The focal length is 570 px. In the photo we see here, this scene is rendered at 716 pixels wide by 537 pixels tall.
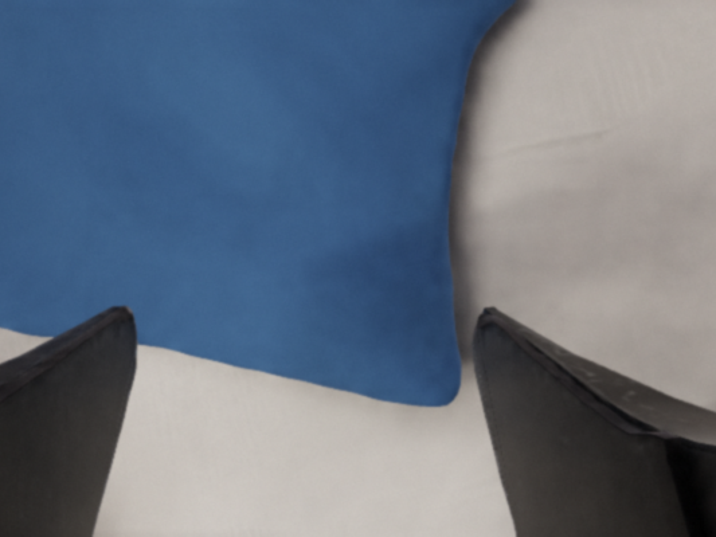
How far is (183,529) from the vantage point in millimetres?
295

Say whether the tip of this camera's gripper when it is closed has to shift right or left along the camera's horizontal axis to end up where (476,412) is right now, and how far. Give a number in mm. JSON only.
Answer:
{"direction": "right", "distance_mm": 67}

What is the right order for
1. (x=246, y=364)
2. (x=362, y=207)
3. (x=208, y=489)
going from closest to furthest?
(x=362, y=207) → (x=246, y=364) → (x=208, y=489)

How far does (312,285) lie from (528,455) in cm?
12.7

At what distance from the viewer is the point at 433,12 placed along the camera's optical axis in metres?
0.22

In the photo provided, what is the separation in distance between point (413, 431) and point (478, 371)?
13.2 cm

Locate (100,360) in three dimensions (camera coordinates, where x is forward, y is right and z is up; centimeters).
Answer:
(12.3, -5.6, -2.0)

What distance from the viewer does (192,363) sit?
0.952ft

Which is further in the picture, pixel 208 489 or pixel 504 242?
pixel 208 489

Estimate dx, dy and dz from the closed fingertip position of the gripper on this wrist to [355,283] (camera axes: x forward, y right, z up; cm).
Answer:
(7.8, 1.2, 0.3)

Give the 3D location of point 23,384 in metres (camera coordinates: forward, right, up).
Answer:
(0.092, -0.055, -0.019)

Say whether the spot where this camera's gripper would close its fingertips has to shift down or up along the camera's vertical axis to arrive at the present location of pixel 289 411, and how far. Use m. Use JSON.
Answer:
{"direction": "down", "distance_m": 0.061}

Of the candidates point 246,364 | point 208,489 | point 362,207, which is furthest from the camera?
point 208,489

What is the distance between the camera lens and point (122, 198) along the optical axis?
9.85 inches

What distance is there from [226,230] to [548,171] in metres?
0.14

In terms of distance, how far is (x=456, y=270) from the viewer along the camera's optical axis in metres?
0.26

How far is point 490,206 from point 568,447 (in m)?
0.17

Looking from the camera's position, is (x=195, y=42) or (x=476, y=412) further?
(x=476, y=412)

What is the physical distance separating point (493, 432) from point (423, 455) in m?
0.14

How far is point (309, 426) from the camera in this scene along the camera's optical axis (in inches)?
10.97

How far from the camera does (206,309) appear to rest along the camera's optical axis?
0.25 meters

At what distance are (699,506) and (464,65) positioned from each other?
195mm

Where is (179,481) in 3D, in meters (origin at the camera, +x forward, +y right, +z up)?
(0.294, -0.093, -0.110)

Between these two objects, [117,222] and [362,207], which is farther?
[117,222]

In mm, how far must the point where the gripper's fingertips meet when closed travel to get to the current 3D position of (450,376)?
105

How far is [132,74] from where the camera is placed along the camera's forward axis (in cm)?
25.6

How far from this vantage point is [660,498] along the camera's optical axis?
0.07 metres
